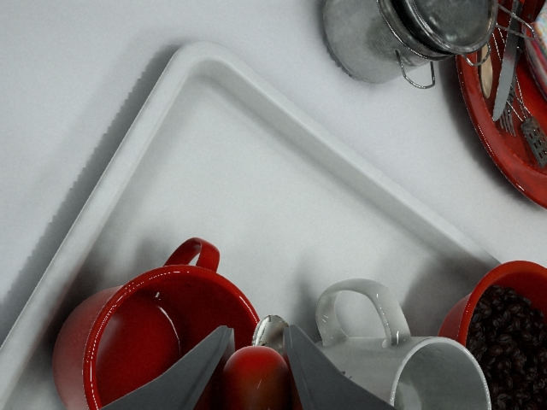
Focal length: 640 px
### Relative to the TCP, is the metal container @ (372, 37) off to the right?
Yes

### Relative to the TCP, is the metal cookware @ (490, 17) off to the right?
Yes

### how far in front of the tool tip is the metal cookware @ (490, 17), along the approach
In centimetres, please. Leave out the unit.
36.1

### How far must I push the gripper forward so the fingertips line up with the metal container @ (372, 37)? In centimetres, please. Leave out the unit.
34.5

